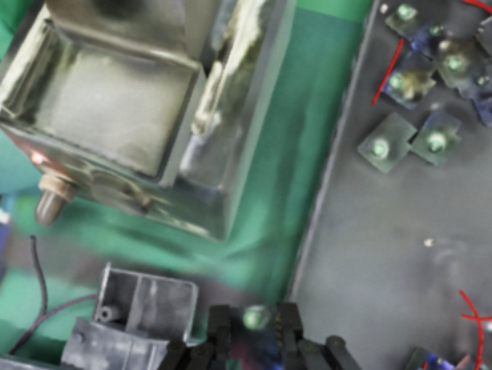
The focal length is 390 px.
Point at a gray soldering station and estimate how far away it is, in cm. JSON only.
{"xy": [182, 3], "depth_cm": 13.3}
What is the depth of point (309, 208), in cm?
24.6
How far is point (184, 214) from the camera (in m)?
0.20
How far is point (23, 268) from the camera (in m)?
0.24
